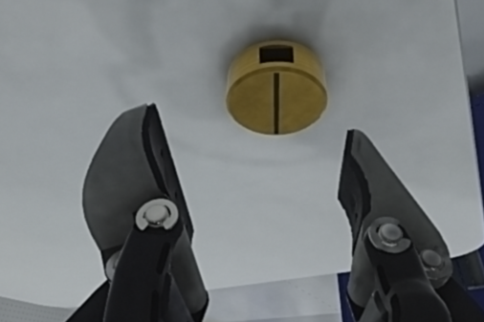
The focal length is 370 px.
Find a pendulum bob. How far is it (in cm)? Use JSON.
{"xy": [267, 70], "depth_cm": 13.1}
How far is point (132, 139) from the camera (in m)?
0.087
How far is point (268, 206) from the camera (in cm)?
26.1
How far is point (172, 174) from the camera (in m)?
0.110
